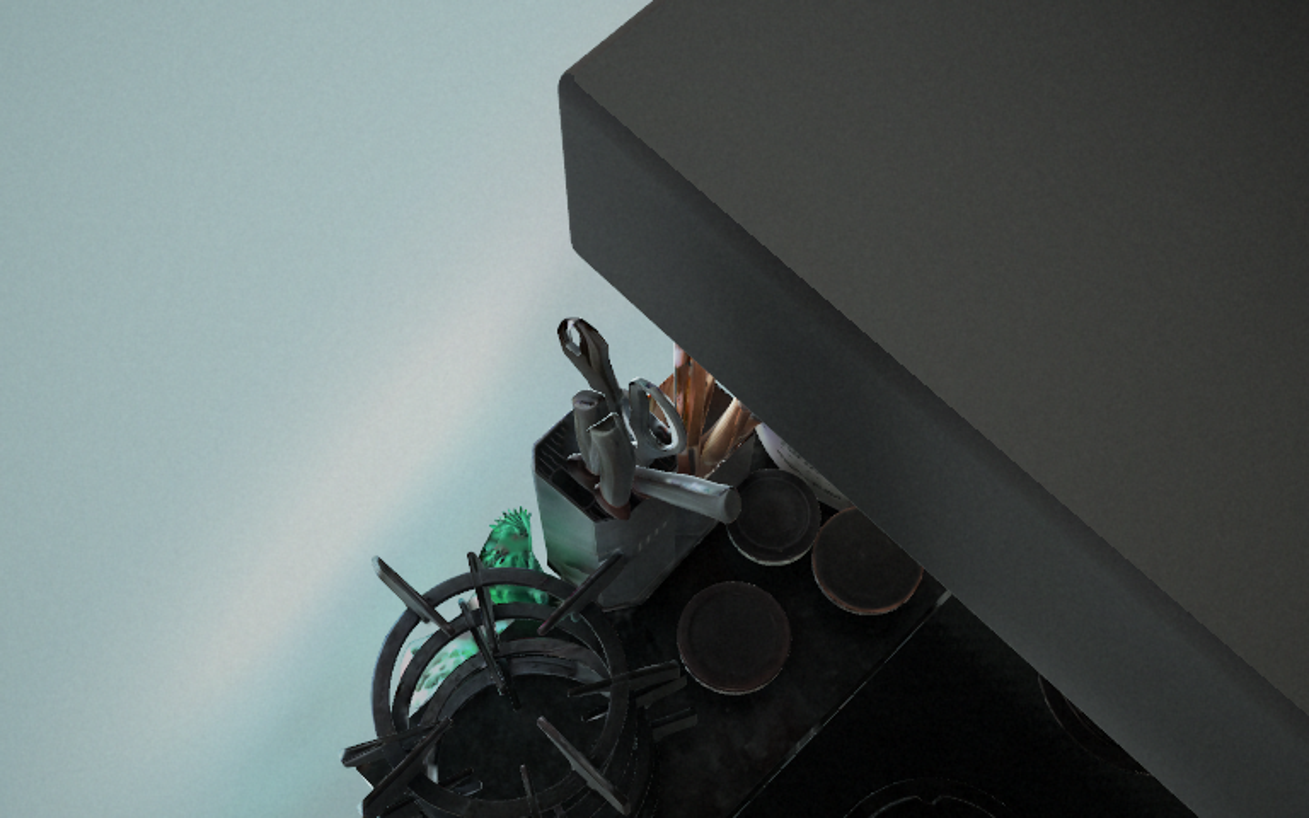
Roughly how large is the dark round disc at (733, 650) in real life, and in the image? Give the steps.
Physical size ~ 8.1 cm
Opposite edges: (733, 581), (733, 694)
Size in the image = 694 - 581 = 113 px
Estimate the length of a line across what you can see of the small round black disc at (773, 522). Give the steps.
Physical size ~ 7.1 cm
Opposite edges: (762, 564), (788, 472)
Size in the image = sqrt((788 - 762)**2 + (564 - 472)**2) = 96 px
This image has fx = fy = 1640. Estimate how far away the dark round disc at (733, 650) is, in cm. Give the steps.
Depth = focal length * physical size / size in the image = 1640 * 8.1 / 113 = 117.6 cm
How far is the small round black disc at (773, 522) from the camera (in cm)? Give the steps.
Depth = focal length * physical size / size in the image = 1640 * 7.1 / 96 = 121.3 cm
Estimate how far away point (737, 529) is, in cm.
117.3
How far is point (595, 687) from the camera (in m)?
1.056
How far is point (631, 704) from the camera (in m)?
1.081
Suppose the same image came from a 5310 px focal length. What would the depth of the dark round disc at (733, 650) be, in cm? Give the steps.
Depth = focal length * physical size / size in the image = 5310 * 8.1 / 113 = 380.6 cm
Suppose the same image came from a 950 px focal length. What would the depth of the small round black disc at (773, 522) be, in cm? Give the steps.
Depth = focal length * physical size / size in the image = 950 * 7.1 / 96 = 70.3 cm
